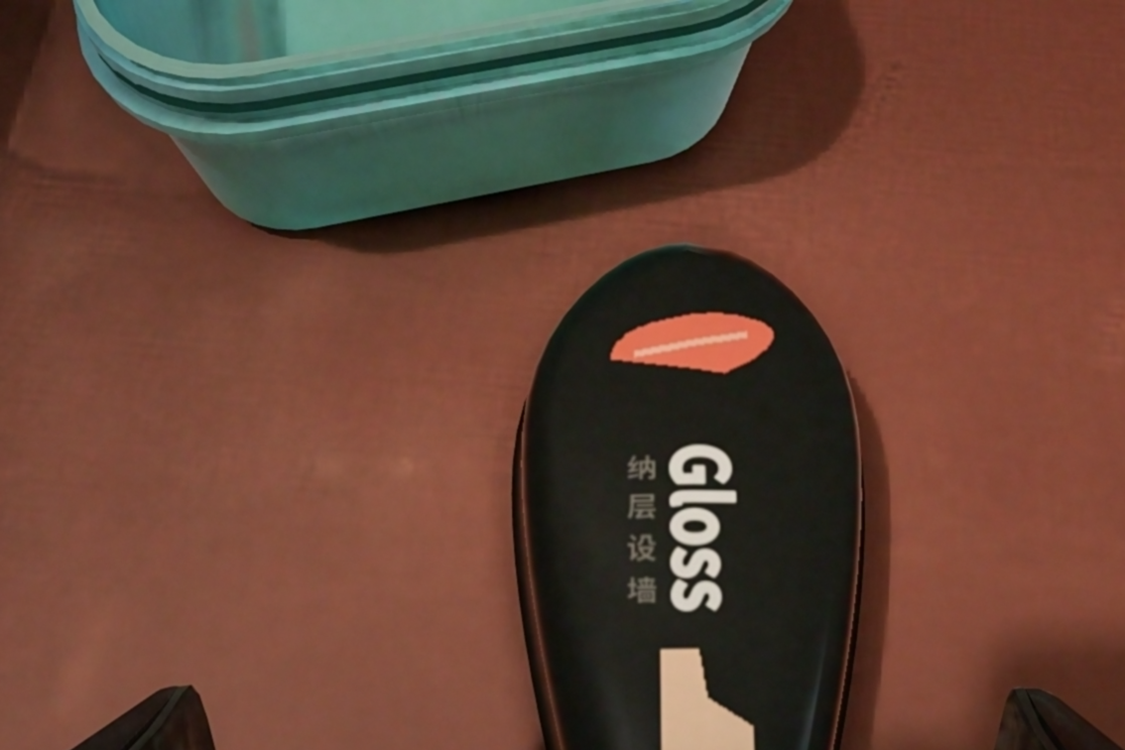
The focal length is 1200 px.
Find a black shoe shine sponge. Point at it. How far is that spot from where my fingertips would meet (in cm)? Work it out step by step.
Where the fingertips would meet: pixel (596, 747), depth ≈ 11.1 cm
Black shoe shine sponge: pixel (728, 622), depth ≈ 16.4 cm
Ahead = object depth - fingertip depth = 16.4 - 11.1 = 5.3 cm
Right of the fingertips ≈ 1.6 cm
Down from the fingertips ≈ -0.5 cm
Total distance = √(ahead² + right² + down²) = √(5.3² + 1.6² + (-0.5)²) = 5.6 cm
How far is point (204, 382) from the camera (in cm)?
21.6
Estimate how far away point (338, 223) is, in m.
0.228
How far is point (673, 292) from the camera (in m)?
0.183
